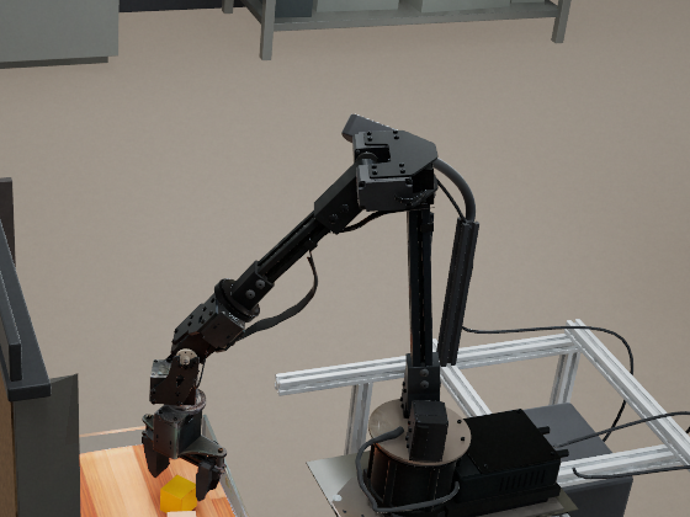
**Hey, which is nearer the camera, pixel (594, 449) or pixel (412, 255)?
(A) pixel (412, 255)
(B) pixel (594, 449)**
(A)

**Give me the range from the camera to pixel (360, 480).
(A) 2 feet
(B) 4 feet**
(B)

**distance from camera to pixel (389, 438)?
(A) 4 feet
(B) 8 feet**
(A)

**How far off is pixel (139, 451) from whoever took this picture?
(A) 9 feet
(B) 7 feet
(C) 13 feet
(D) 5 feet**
(D)

